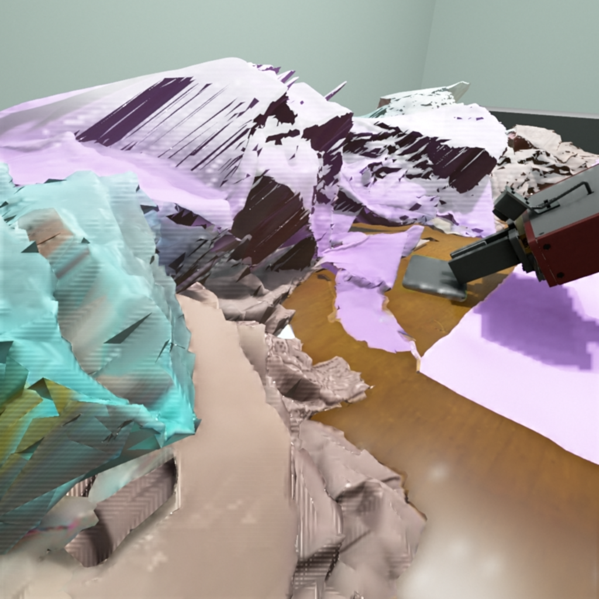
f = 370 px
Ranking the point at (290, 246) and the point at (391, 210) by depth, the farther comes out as the point at (391, 210).
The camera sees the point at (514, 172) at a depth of 64.7 cm.
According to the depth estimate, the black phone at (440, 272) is 42.0 cm from the camera.
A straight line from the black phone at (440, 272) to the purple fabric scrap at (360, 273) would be 9.8 cm long.
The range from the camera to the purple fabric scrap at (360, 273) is 39.3 cm.
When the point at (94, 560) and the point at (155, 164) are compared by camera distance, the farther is the point at (155, 164).
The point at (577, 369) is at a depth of 29.2 cm.
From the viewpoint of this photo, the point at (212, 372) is 14.7 cm away.
